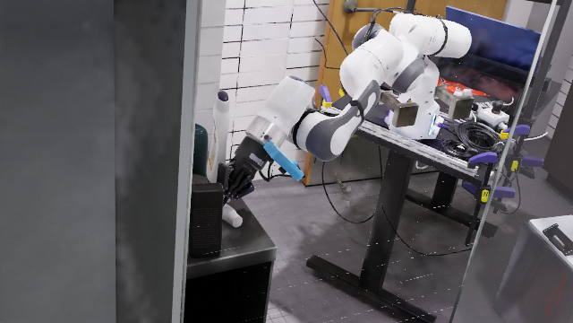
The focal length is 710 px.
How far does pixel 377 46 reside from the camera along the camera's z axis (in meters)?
1.81

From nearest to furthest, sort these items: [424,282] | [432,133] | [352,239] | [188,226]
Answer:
[188,226] → [432,133] → [424,282] → [352,239]

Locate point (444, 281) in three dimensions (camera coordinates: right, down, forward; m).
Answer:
(0.667, 0.505, 3.017)

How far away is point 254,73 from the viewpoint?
317.4cm

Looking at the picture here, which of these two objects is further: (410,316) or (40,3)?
(410,316)

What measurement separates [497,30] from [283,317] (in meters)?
1.30

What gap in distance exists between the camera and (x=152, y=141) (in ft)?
4.73

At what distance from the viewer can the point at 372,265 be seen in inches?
107.52

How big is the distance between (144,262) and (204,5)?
614mm

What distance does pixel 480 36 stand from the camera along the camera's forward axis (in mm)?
2562

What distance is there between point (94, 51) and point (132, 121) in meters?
0.20

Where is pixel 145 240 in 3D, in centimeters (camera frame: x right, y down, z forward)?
(-31.8, 17.9, 161.4)

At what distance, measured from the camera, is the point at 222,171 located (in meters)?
1.59

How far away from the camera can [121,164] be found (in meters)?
1.74

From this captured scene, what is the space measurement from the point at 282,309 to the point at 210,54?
1.30 m

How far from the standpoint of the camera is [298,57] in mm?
3235

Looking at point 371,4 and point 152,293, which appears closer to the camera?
point 152,293
